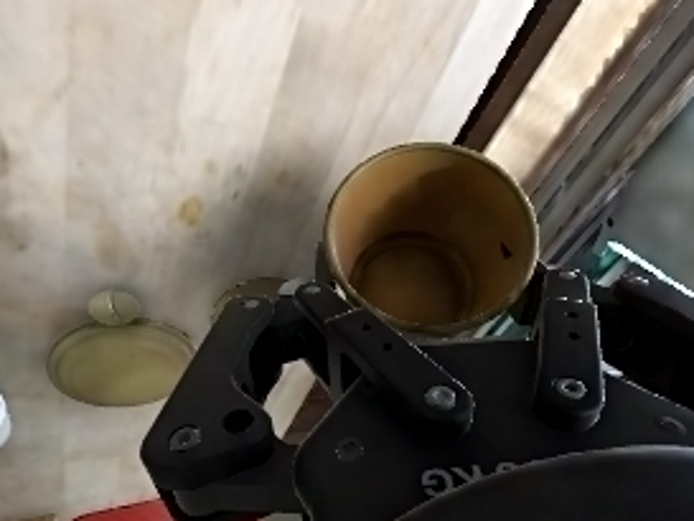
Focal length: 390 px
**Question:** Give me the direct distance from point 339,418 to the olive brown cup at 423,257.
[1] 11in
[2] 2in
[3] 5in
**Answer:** [3] 5in

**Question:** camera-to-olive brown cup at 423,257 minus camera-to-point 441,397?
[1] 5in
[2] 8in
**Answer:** [1] 5in

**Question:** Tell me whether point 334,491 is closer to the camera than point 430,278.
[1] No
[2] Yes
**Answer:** [2] Yes

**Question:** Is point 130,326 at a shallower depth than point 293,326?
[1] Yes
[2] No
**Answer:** [2] No

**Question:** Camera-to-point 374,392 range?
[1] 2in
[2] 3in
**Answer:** [2] 3in

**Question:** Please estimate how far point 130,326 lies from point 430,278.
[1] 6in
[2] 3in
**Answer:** [1] 6in

